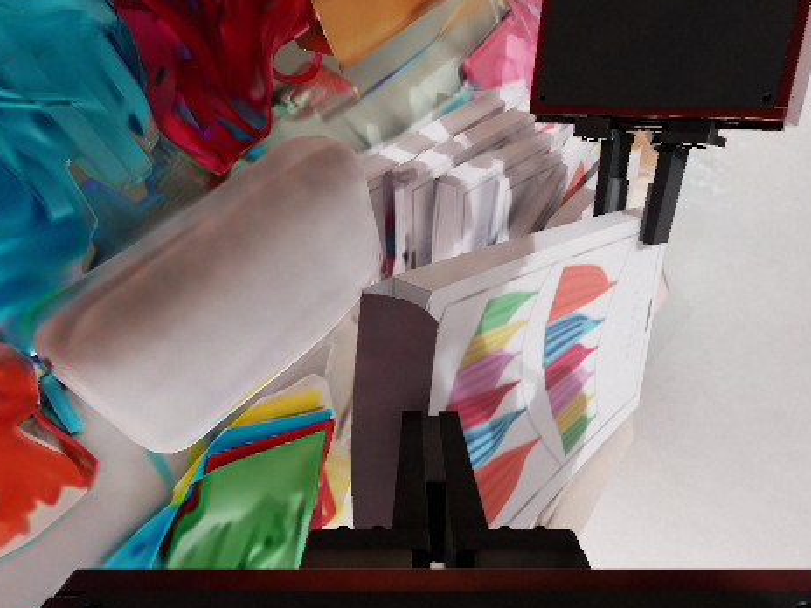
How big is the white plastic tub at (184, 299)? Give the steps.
Real size ≈ 19.3 cm
Opposite edges: (81, 398), (370, 201)
Apparent size = √((370 - 81)² + (398 - 201)²) = 350 px
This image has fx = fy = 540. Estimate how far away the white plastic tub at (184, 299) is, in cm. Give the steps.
Depth = focal length × real size / apparent size = 540 × 19.3 / 350 = 29.8 cm
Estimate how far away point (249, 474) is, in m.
0.40
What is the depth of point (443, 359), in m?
0.22
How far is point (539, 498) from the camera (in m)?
0.29
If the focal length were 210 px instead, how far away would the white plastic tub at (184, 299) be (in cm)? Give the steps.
Depth = focal length × real size / apparent size = 210 × 19.3 / 350 = 11.6 cm
